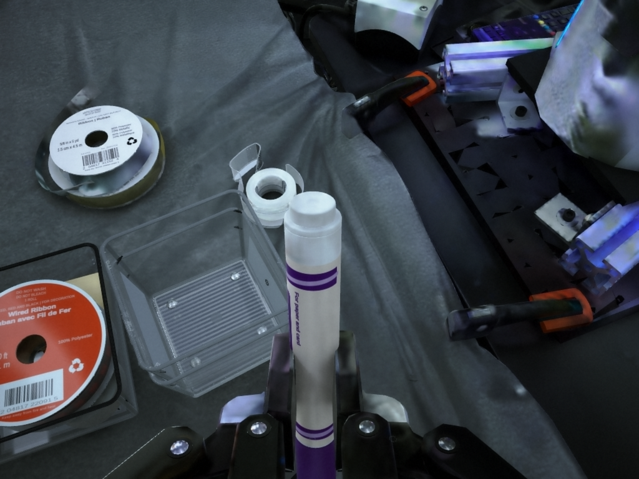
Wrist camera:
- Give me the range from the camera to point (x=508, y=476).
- Approximately 0.116 m.
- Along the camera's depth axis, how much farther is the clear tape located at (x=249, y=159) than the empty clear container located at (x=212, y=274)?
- Estimated 0.086 m.
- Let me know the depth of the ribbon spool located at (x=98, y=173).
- 0.451 m.
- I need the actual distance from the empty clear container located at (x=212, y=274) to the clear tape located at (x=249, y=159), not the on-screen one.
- Roughly 0.135 m.
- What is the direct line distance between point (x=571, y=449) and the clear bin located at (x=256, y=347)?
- approx 0.230 m
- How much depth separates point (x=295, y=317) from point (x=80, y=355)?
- Estimated 0.203 m.
